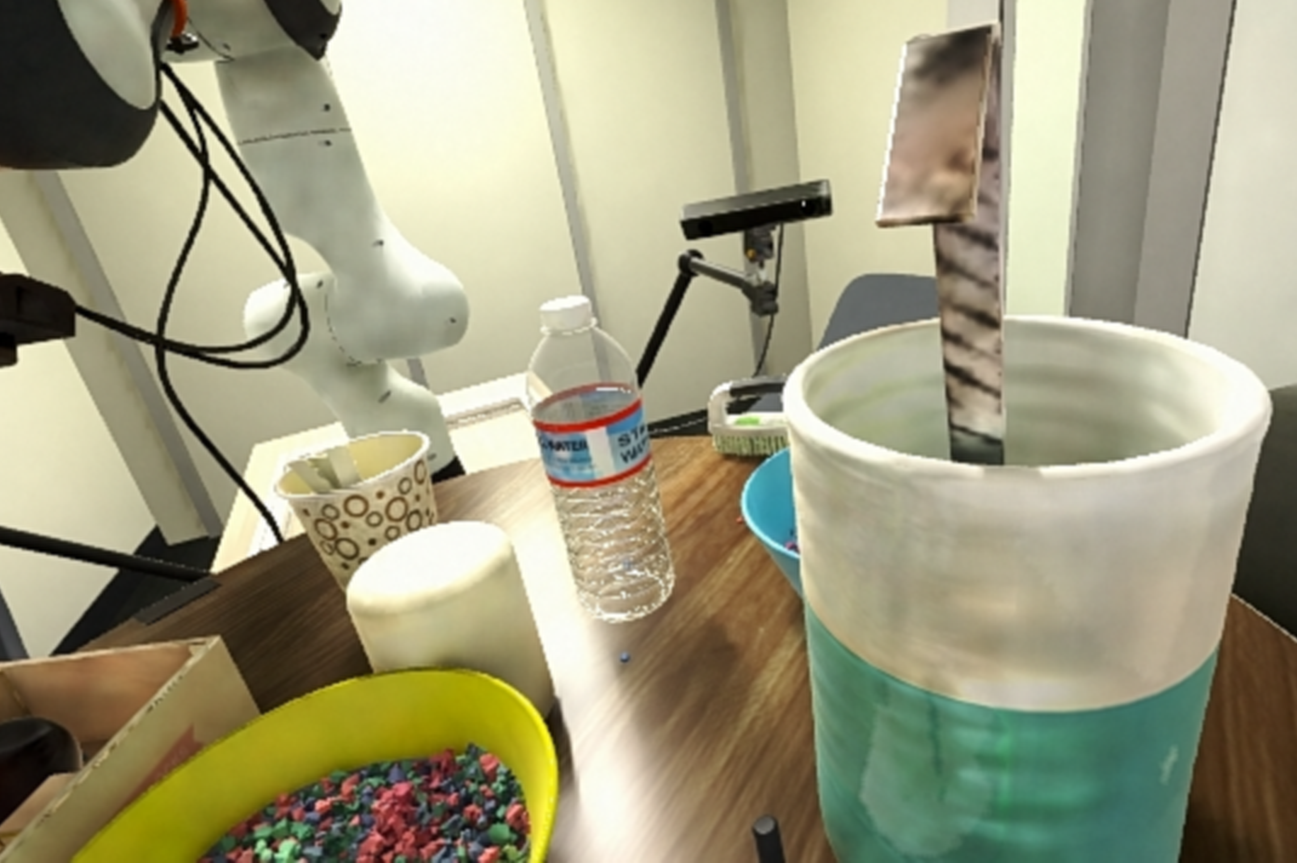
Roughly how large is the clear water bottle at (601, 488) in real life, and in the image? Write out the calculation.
True size: about 17.9 cm
Opposite edges: (570, 327), (628, 620)
Size in pixels = sqrt((628 - 570)^2 + (620 - 327)^2) = 299 px
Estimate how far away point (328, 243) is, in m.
0.72
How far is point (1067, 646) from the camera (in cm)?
17.0
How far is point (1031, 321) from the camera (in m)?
0.26
